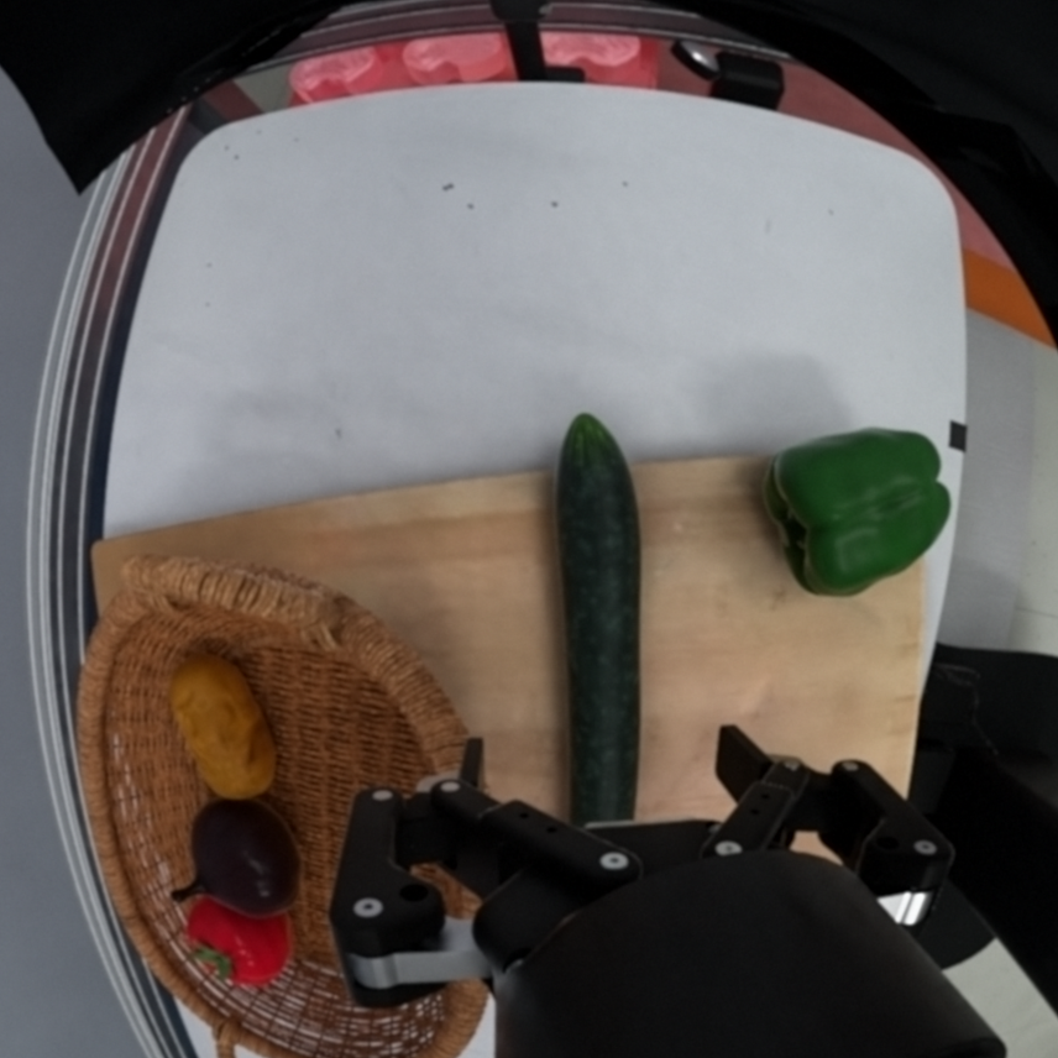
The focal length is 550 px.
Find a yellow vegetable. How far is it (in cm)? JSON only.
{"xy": [232, 749], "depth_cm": 27.5}
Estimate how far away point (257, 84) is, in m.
0.771
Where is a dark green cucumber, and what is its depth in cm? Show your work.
Position in the image: (595, 710)
Edge pixels: (562, 621), (640, 618)
Span in pixels = √((640 - 562)² + (621 - 618)²) = 78 px
Real span ≈ 3.7 cm
Depth = focal length × real span / span in pixels = 550 × 3.7 / 78 = 26.1 cm
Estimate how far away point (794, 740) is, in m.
0.284
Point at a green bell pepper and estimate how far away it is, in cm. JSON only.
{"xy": [865, 535], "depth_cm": 19.7}
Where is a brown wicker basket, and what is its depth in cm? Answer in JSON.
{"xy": [310, 612], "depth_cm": 20.2}
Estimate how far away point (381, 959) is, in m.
0.088
